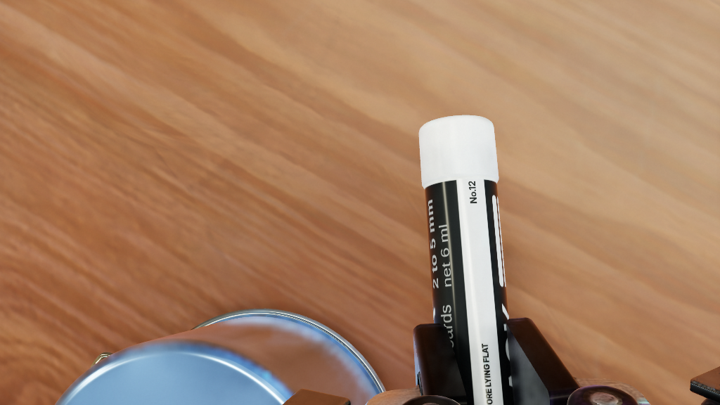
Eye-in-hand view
Euclidean the surface at (198, 131)–the marker at (470, 294) (centimetres): 14.2
less depth (the surface at (612, 396) vs the marker at (470, 294)): surface at (612, 396)
depth of the surface at (146, 49) (centimetres): 27.3
